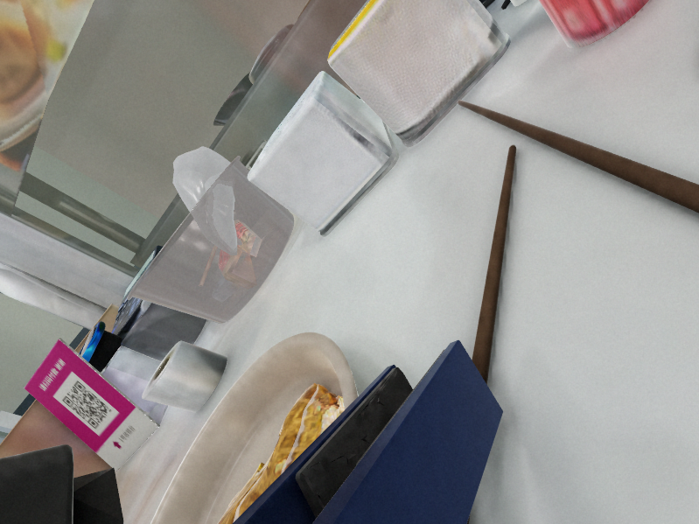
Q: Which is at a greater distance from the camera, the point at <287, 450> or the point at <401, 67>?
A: the point at <401, 67>
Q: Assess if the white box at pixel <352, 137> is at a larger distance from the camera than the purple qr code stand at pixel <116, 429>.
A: no
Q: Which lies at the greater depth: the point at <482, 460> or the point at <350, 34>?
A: the point at <350, 34>
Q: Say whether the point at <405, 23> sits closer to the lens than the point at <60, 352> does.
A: yes
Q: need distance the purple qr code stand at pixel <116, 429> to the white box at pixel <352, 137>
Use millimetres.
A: around 468 mm
